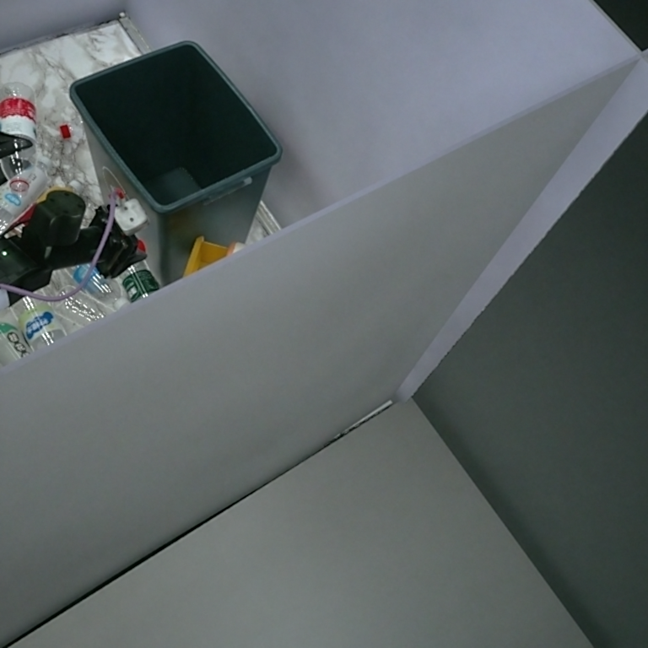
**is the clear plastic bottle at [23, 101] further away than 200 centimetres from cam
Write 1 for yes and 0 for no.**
0

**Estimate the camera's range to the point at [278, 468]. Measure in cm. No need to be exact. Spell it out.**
One hundred forty-three centimetres.

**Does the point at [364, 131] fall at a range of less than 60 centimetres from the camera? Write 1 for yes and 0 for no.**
0

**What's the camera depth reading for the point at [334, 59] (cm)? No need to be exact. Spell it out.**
One hundred twenty centimetres.

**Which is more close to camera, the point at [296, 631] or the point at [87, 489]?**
The point at [87, 489].

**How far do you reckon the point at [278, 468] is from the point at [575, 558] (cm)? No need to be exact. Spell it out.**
One hundred twenty-nine centimetres.

